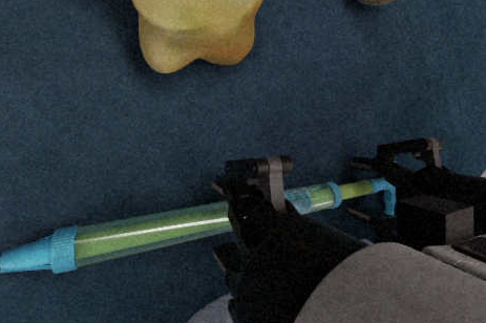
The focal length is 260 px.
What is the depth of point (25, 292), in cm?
20.1
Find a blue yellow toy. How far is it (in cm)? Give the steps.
Pixel: (131, 239)
Endpoints: (110, 221), (117, 257)
Apparent span = √((117 − 110)² + (257 − 221)²) = 37 px
True span ≈ 2.8 cm
Distance = focal length × true span / apparent span = 260 × 2.8 / 37 = 19.7 cm
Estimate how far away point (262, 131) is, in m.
0.290
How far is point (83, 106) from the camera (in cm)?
21.5
